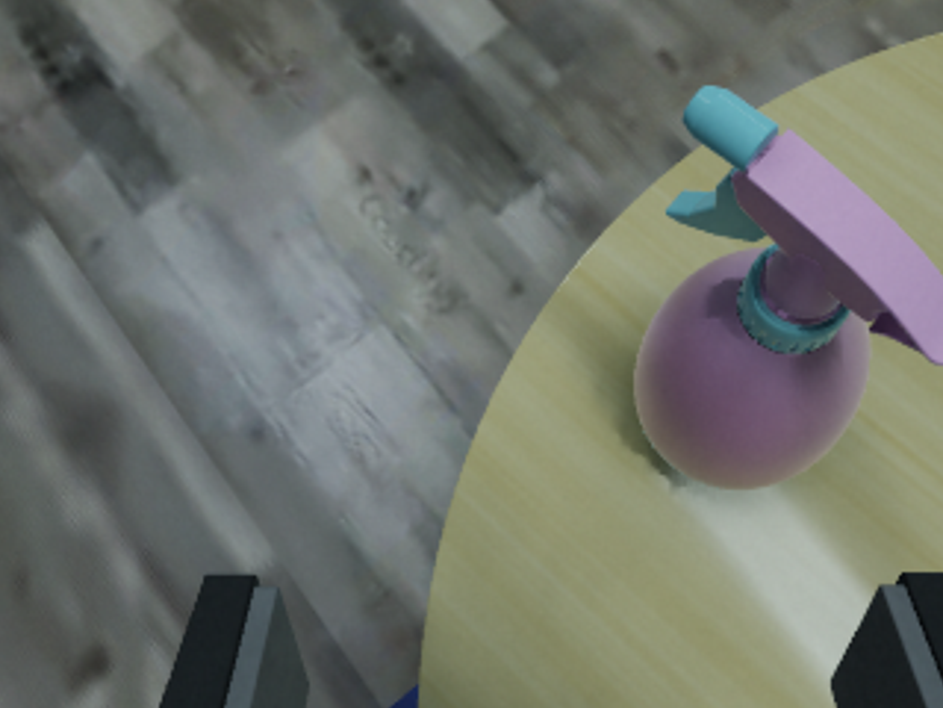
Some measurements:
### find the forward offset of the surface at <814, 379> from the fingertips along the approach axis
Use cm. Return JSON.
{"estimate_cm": 11.4}

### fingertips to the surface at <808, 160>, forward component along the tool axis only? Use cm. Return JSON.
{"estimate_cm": 10.0}

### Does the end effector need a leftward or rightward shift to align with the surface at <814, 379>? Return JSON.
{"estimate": "right"}

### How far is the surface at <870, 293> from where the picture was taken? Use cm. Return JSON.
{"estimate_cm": 18.7}

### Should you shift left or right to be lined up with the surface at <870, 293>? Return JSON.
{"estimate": "right"}

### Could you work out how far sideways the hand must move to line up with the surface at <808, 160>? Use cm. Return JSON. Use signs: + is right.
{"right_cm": 5.4}

